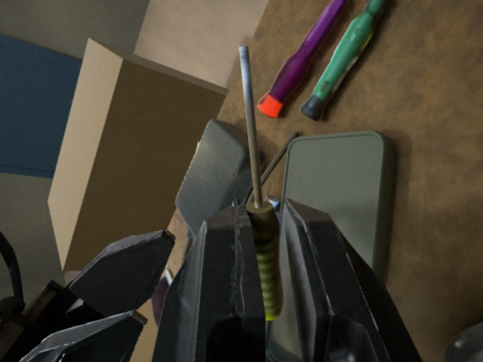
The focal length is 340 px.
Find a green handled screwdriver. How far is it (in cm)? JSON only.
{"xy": [353, 48], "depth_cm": 22.7}
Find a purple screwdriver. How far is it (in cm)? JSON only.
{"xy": [285, 79], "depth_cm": 26.7}
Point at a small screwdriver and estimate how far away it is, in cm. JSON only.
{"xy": [262, 234], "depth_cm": 9.9}
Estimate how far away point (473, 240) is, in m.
0.171
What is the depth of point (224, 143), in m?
0.304
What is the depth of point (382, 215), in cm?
19.8
